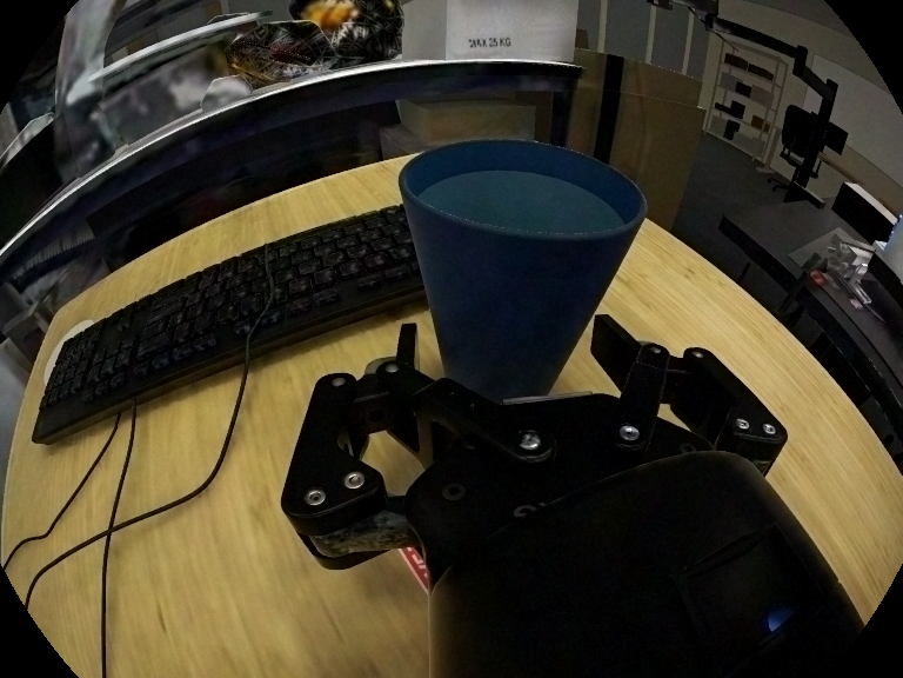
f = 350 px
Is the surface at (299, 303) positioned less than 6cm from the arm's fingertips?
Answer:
No
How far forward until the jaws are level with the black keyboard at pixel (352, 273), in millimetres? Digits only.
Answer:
71
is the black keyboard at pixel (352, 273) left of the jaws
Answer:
Yes
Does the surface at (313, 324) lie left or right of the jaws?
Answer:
left
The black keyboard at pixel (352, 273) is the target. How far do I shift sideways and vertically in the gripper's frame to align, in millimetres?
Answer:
left 92 and up 10
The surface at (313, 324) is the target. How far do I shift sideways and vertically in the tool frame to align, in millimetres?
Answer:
left 112 and down 11
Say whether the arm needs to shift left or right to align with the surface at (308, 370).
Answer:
left
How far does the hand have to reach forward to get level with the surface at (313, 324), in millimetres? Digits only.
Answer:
35
